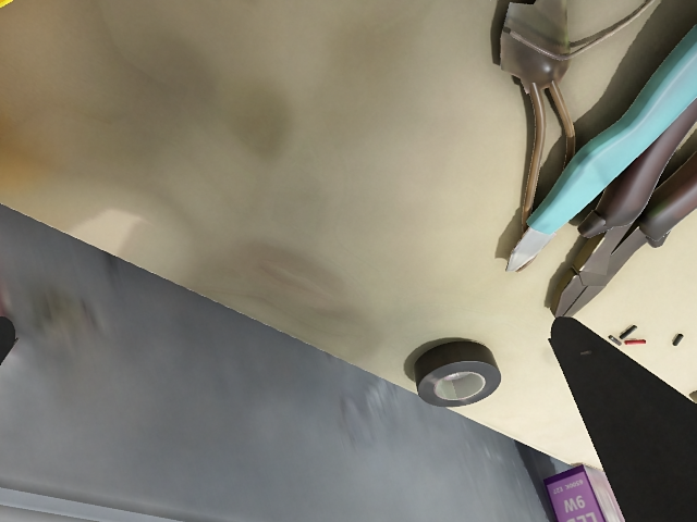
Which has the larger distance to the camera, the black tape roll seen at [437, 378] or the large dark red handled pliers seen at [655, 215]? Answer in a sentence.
It would be the black tape roll.
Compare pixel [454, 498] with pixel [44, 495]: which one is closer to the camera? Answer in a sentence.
I'd say pixel [44, 495].
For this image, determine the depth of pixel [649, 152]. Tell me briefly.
Estimated at 18.5 cm.
